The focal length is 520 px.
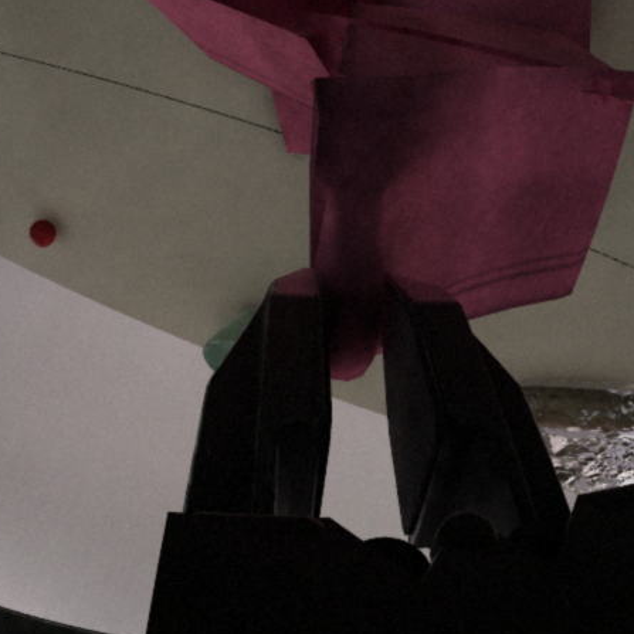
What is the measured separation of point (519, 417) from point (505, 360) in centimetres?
44.3

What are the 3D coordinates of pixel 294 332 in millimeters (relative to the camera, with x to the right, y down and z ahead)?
(-3, 2, 69)

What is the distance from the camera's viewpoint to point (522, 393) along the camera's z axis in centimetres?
7.0

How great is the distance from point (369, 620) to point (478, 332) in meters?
0.455

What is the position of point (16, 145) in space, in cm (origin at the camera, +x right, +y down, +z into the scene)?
(-29.9, -16.2, 43.5)

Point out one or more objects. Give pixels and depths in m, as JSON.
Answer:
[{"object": "pink garment", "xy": [494, 9], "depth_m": 0.161}]

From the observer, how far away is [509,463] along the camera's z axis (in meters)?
0.053

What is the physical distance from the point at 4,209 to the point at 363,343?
62.1 centimetres

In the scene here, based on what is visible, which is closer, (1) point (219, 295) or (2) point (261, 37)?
(2) point (261, 37)

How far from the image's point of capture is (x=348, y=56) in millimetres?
101

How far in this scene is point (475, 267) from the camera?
132 mm

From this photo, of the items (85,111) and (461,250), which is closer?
(461,250)

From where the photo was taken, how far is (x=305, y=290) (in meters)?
0.081

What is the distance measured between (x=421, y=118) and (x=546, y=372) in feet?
1.463

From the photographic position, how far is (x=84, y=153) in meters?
0.414

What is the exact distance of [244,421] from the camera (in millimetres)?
64

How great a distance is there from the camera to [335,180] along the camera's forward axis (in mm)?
90

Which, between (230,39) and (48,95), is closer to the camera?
(230,39)
